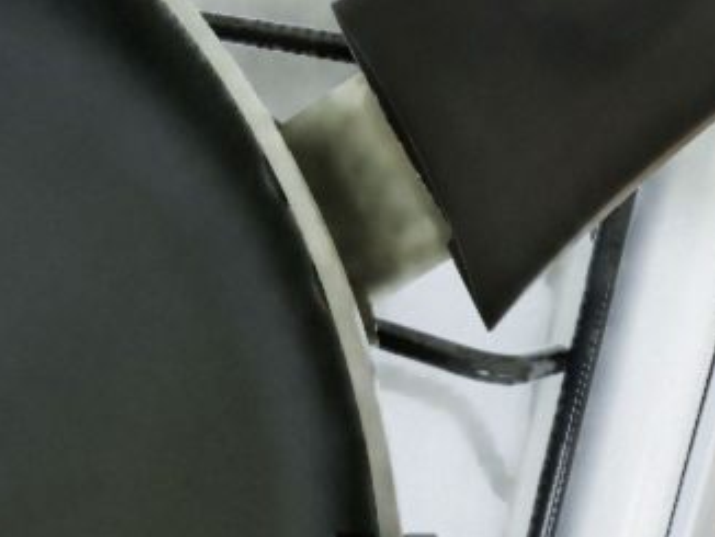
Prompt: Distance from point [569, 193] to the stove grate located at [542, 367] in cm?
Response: approx. 9.9 cm

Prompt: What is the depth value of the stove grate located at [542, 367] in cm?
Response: approx. 20.5 cm

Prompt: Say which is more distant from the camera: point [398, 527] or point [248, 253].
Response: point [248, 253]

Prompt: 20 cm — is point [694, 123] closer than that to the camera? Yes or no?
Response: yes

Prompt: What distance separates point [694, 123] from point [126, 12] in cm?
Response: approx. 11.6 cm

